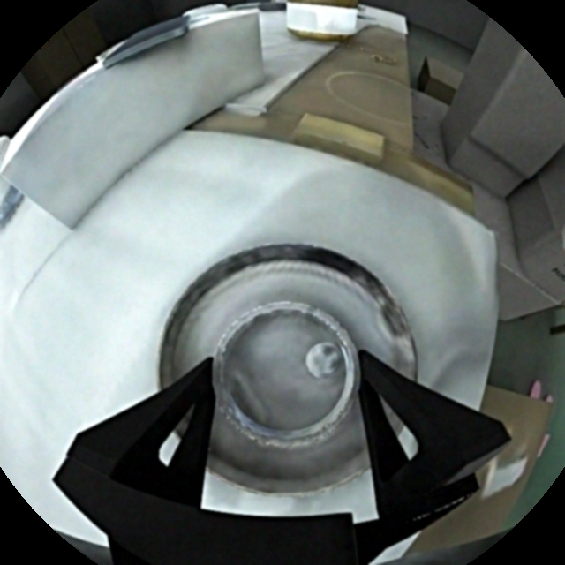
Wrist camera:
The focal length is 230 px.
From where the picture was taken, the round container at (303, 35) is about 27 cm away.
In the real scene, the surface at (361, 303) and the surface at (97, 159) are separated by 23 cm, point to point.
For the surface at (95, 129) versus the surface at (97, 159), closer to the camera is the surface at (95, 129).
Of the surface at (123, 346) and the yellow-tan rectangular block at (350, 139), the more distant from the viewpoint is the yellow-tan rectangular block at (350, 139).
Depth comparison of the surface at (232, 408) and the surface at (481, 331): the farther is the surface at (481, 331).
In this image, the depth of the surface at (361, 303) is roughly 12 cm.
The direct distance between the yellow-tan rectangular block at (350, 139) and the surface at (232, 408) works out to 21 cm.
